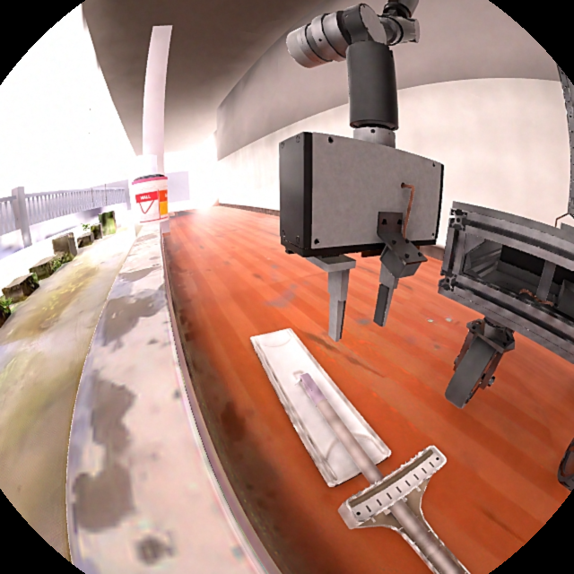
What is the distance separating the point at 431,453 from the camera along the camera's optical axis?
227 millimetres

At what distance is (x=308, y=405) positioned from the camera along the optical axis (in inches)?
15.66

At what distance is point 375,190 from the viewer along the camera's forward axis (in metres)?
0.160

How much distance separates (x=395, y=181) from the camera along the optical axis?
164mm

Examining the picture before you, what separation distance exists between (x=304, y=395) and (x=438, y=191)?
392 millimetres

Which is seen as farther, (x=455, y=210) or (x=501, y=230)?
(x=455, y=210)

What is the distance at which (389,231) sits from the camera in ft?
0.578

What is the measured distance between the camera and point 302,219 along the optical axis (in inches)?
5.86

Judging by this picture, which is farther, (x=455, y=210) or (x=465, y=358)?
(x=465, y=358)

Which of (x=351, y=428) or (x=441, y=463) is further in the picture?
(x=351, y=428)

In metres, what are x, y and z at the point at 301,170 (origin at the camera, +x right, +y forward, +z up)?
(0.009, 0.138, 0.072)

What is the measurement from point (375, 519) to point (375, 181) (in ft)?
1.237

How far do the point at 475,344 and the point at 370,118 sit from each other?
15.00 inches

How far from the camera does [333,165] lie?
14.1 centimetres

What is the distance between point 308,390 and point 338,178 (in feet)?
1.215

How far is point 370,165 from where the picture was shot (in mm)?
150

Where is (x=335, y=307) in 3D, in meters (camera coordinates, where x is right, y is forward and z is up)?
(0.043, 0.209, -0.018)
